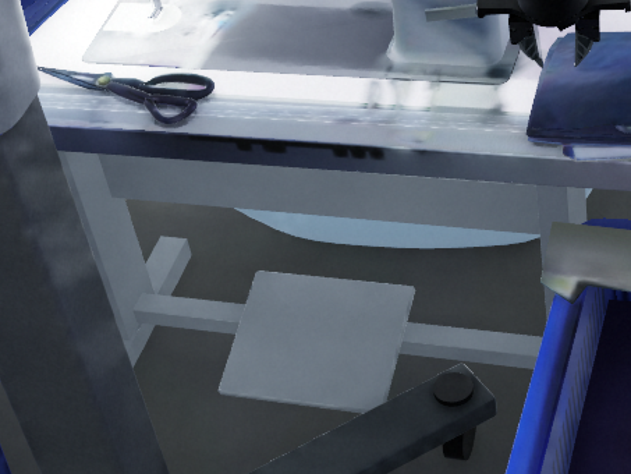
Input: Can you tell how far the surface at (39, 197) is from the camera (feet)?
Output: 5
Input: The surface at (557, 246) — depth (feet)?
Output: 5
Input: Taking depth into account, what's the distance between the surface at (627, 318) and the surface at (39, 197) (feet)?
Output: 2
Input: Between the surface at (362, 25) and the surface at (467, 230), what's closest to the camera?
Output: surface at (362, 25)
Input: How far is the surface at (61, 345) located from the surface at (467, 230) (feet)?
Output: 3
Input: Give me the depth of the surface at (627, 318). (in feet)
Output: 5
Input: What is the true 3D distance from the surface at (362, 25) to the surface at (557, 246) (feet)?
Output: 1
